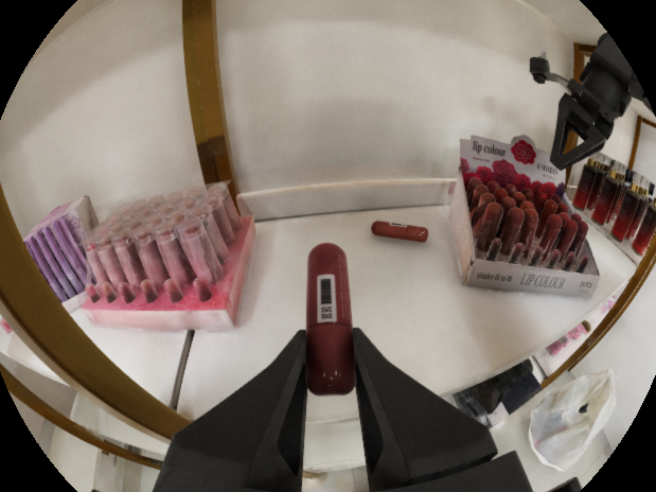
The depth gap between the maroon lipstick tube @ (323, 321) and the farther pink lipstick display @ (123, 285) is 8.4 centimeters.
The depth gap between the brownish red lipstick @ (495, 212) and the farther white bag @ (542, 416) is 39.1 centimeters.
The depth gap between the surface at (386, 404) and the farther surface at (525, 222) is 17.9 centimeters.
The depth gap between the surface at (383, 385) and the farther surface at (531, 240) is 17.3 centimeters.
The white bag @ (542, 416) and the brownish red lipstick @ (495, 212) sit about 125.1 centimeters from each other.
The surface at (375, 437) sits 7.0 centimeters from the camera.
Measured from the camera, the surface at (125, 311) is 18.5 centimeters away.
